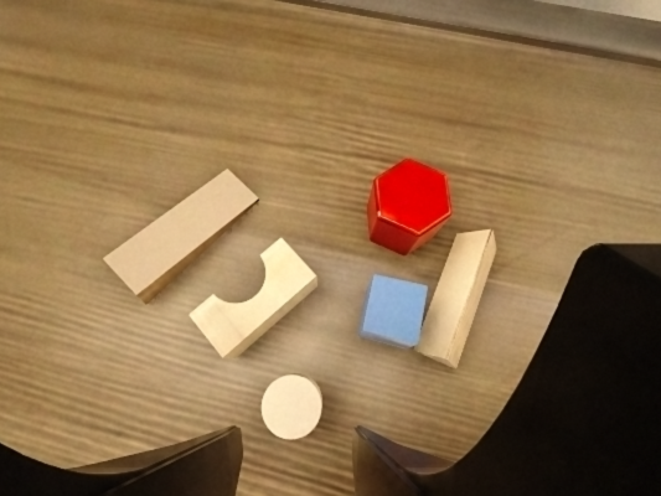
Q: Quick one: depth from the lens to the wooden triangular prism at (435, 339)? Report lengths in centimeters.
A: 21.6 centimeters
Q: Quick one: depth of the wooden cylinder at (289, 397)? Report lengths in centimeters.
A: 19.1 centimeters
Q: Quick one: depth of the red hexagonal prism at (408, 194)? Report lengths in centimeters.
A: 20.9 centimeters
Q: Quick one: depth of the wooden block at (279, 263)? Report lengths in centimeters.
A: 20.9 centimeters
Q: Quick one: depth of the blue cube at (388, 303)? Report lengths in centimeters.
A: 20.3 centimeters
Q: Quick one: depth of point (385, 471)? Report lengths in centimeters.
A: 6.9 centimeters
